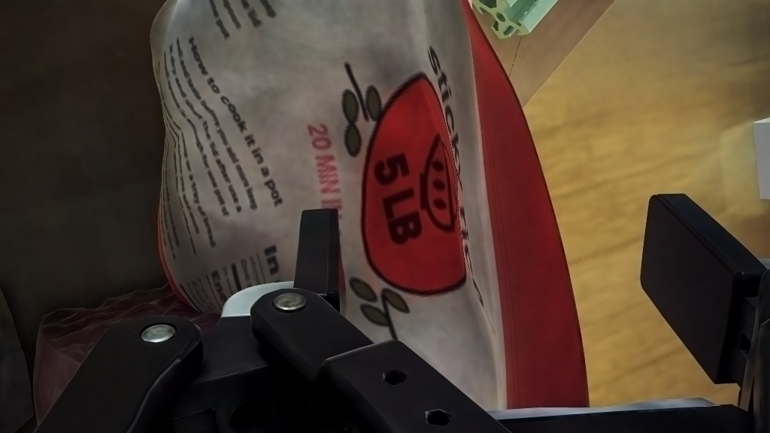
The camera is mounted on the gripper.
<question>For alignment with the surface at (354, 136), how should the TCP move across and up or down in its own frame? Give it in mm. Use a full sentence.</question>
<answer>In the gripper's own frame, pointing the fingers straight at the surface at (354, 136) calls for a shift of 26 millimetres left and 11 millimetres down.</answer>
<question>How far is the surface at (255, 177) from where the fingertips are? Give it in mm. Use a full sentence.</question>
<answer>The separation between the fingertips and the surface at (255, 177) measures 139 millimetres.</answer>
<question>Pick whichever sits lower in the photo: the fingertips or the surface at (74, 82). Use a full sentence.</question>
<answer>The fingertips are lower in the photo.</answer>
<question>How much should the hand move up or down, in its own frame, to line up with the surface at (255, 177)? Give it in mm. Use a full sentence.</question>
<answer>In the end effector's frame, the vertical correction needed to align with the surface at (255, 177) is 31 millimetres down.</answer>
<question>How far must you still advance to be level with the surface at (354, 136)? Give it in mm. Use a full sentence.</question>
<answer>Ignoring sideways offset, the surface at (354, 136) is ahead of the fingertips along the gripper's axis by 104 millimetres.</answer>
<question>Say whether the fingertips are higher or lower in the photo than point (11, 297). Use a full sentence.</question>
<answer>In the photo, the fingertips appear higher than point (11, 297).</answer>
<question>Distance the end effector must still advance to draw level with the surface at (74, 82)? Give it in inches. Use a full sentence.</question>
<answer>Depth-wise, along the approach, the surface at (74, 82) lies in front of the fingers by 8.3 inches.</answer>
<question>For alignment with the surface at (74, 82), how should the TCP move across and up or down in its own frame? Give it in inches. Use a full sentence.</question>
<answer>To line the gripper up with the surface at (74, 82) in its own frame, it should move 5.8 inches left and 0.7 inches down.</answer>
